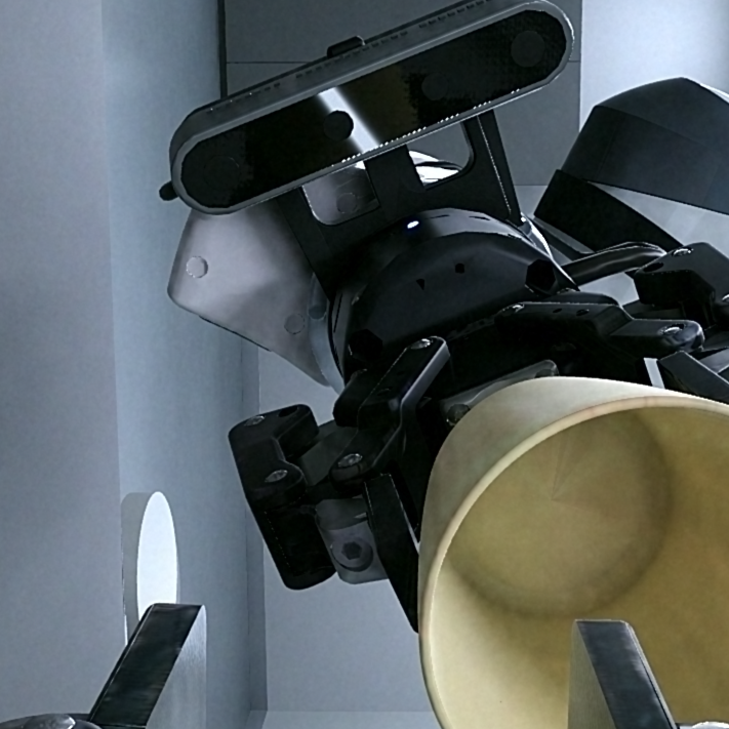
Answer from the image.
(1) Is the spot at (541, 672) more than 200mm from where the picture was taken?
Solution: yes
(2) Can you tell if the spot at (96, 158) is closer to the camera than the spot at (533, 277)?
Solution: no
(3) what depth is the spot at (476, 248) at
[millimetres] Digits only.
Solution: 345
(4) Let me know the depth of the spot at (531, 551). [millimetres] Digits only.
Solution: 275
